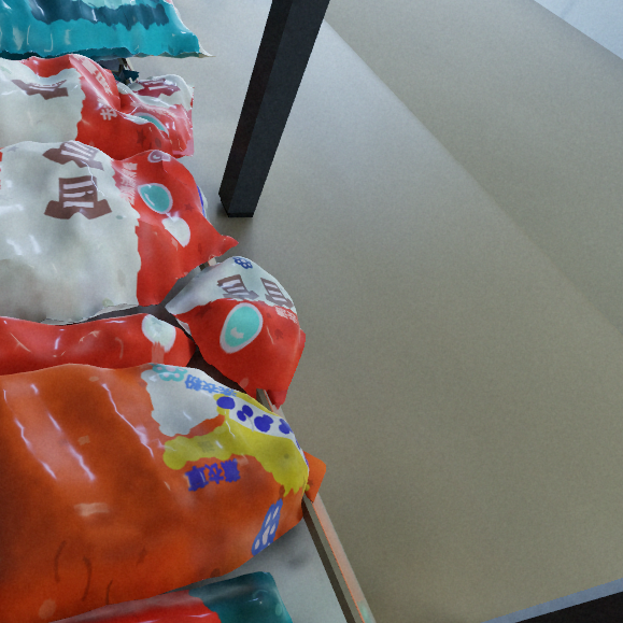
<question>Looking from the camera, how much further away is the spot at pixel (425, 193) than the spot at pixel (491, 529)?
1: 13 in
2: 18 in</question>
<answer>2</answer>
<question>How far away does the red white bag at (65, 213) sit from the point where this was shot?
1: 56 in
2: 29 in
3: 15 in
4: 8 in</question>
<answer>3</answer>
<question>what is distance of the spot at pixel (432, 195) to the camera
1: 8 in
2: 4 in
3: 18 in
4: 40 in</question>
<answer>4</answer>
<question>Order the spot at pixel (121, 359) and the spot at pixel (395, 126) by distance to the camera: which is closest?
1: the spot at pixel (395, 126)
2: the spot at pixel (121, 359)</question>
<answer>2</answer>
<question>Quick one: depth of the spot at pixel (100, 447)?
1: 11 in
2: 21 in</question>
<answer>1</answer>
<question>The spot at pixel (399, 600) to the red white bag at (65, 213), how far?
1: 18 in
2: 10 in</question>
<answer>1</answer>
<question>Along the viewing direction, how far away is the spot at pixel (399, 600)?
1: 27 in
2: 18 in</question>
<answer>2</answer>
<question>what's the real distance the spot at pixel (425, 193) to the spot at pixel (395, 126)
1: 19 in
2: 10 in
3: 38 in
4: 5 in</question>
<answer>2</answer>
